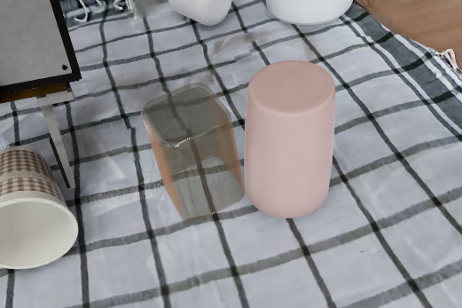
The pink cup at 298,121 to the brown checked paper cup at 26,215, how far?
Approximately 26.2 centimetres
How wide is the pink cup at 298,121 where the fingers would close on it?
Approximately 6.4 centimetres
The pink cup at 298,121 — real length?
Approximately 12.3 centimetres
What depth does the camera see the pink cup at 298,121 at?
Approximately 23.1 centimetres
